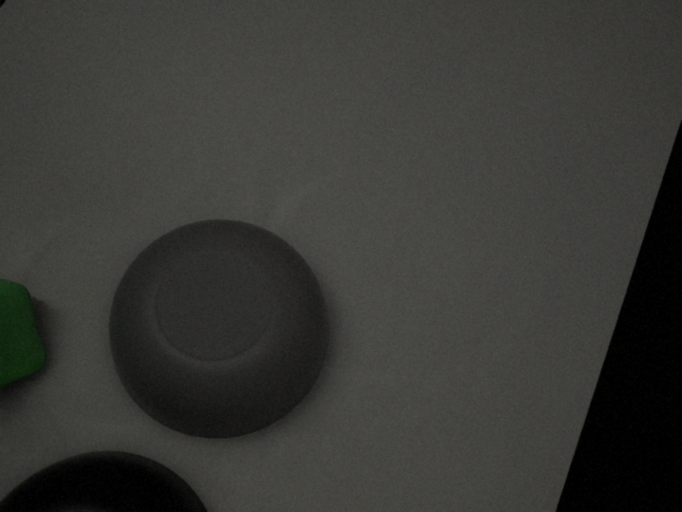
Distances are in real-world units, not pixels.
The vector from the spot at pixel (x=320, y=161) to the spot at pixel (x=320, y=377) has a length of 18 cm.
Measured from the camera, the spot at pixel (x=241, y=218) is 65 cm away.
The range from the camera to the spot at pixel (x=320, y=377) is 61 cm.
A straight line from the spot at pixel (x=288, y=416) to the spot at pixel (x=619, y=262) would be 30 cm long.
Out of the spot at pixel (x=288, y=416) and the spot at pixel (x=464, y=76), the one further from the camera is the spot at pixel (x=464, y=76).
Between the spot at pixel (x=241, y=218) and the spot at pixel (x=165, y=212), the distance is 6 cm.
